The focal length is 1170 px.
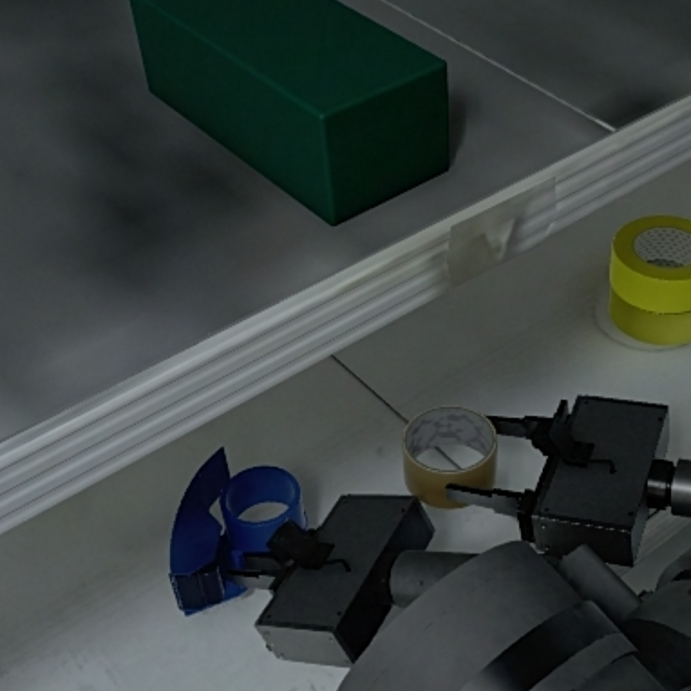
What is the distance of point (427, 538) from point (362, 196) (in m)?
0.389

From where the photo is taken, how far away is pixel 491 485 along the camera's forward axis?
103.8 centimetres

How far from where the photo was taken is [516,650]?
1.176 ft

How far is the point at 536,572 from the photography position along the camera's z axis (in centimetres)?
38.7

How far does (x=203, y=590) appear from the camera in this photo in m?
1.052

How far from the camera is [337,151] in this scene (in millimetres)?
688

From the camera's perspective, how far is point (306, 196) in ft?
2.385

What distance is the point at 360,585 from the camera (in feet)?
3.060

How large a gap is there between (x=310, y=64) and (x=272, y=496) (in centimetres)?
53.9

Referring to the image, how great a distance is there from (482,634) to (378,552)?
0.597 m

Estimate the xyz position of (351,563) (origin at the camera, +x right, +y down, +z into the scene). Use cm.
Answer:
(0.6, 17.8, 96.1)

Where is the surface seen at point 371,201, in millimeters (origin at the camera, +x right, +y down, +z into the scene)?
(17, -88, 727)

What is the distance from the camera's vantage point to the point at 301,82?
69.7 cm

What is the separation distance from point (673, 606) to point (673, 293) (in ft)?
3.064
